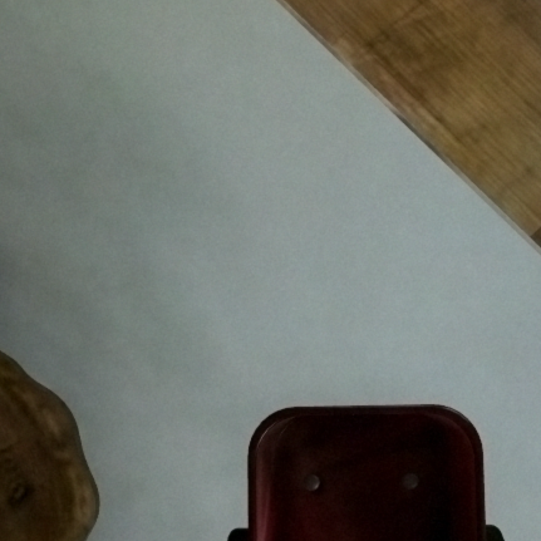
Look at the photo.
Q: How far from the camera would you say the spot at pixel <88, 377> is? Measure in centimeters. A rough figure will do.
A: About 19 centimeters.
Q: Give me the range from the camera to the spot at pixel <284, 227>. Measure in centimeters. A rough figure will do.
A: About 19 centimeters.
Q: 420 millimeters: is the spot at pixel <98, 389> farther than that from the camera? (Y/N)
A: N.
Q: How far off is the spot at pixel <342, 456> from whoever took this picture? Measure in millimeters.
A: About 115 millimeters.
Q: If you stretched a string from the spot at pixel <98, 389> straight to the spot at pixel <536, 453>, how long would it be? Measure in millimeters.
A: About 171 millimeters.
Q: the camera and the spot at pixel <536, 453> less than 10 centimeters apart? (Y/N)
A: N.
